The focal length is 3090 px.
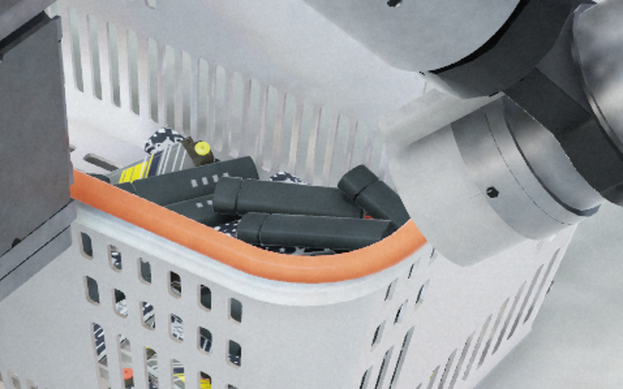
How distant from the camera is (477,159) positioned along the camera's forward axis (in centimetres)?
100.3

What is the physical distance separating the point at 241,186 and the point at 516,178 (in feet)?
2.09

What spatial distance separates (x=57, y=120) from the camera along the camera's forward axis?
1213 millimetres

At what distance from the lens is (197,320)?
132.3 cm

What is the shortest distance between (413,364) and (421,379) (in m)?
0.03

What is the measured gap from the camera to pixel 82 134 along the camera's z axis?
172.3 centimetres

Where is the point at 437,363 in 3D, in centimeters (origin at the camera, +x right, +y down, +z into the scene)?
(5.9, 8.0, 145.1)

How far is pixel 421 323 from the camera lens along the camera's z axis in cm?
138.3

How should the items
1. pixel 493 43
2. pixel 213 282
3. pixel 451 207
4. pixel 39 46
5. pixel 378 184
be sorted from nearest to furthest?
1. pixel 493 43
2. pixel 451 207
3. pixel 39 46
4. pixel 213 282
5. pixel 378 184

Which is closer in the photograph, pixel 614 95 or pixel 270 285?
pixel 614 95

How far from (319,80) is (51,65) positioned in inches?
17.18

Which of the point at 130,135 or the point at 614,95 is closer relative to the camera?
the point at 614,95

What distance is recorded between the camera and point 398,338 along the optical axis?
1.36 meters

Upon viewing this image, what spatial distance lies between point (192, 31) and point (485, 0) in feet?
2.45

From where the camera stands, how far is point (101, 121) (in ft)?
5.65

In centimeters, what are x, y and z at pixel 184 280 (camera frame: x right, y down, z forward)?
(-5.4, 3.6, 130.7)

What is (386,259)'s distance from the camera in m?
1.26
